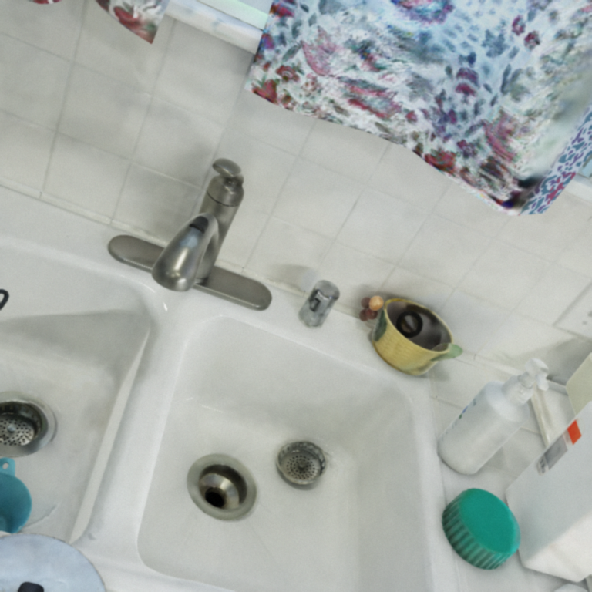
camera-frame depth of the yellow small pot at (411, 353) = 1.07 m.
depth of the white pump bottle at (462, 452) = 0.97 m.
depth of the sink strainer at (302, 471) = 1.12 m.
